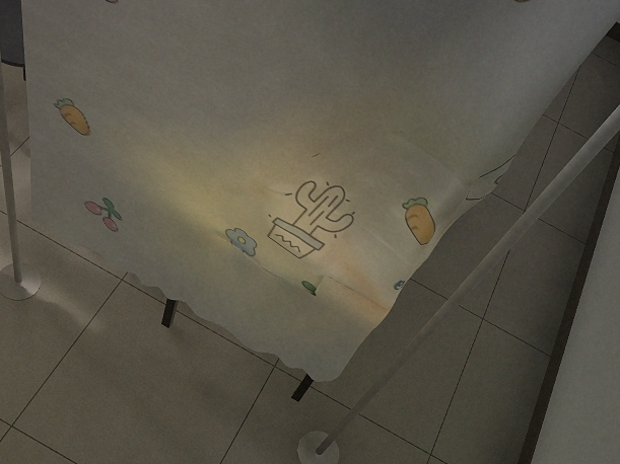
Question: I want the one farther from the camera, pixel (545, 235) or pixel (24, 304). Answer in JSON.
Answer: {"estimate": "pixel (545, 235)"}

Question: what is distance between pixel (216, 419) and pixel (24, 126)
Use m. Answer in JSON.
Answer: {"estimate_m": 1.32}

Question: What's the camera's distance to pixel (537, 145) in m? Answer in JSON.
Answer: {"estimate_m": 3.56}

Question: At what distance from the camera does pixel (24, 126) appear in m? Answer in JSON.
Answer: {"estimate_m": 2.90}

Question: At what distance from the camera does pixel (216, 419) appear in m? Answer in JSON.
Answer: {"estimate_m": 2.49}

